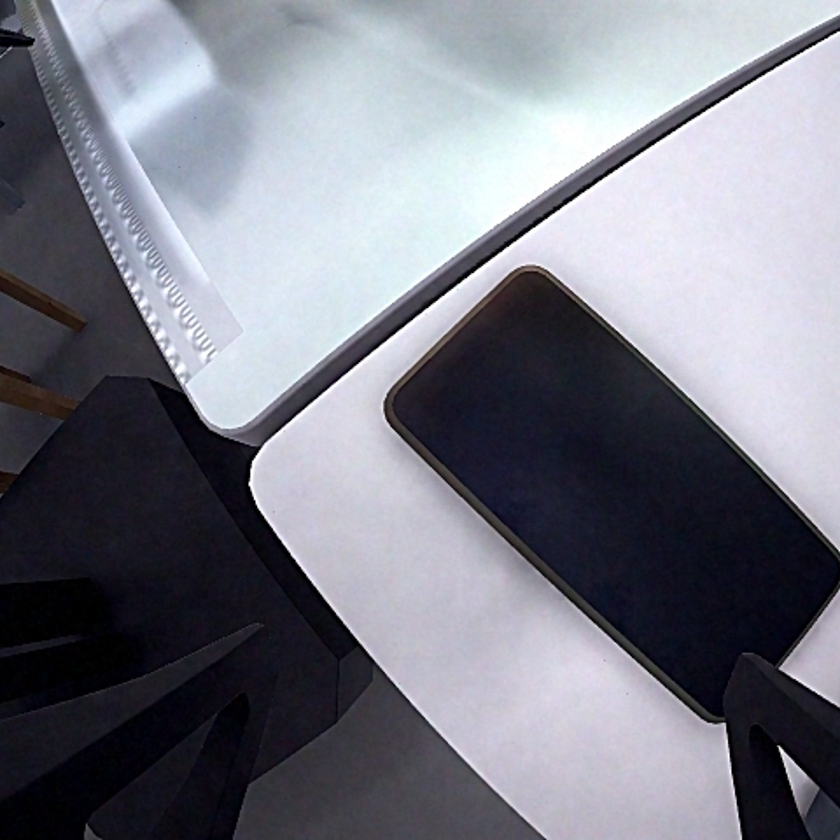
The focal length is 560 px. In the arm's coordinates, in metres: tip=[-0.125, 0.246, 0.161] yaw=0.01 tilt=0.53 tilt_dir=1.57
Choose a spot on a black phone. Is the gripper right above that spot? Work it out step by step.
Black phone: at (681, 529)
Going straight down, the gripper lands at: (503, 612)
Gap right in the picture ~ 0.056 m
Gap up in the picture ~ 0.030 m
Picture right, in the arm's axes = (cos(yaw), sin(yaw)) = (cos(0.01), sin(0.01)) = (1.000, 0.010)
Picture up, in the arm's axes = (-sin(yaw), cos(yaw)) = (-0.010, 1.000)
Move = gap right * picture right + gap up * picture up = 0.056 * (1.000, 0.010) + 0.030 * (-0.010, 1.000) = (0.056, 0.031) m
New position = tip + move = (-0.125, 0.246) + (0.056, 0.031) = (-0.069, 0.277) m
Distance to move = sqrt(0.056**2 + 0.031**2) = 0.064 m
Lined up (within 0.02 m)? 0.064 >= 0.02, so no
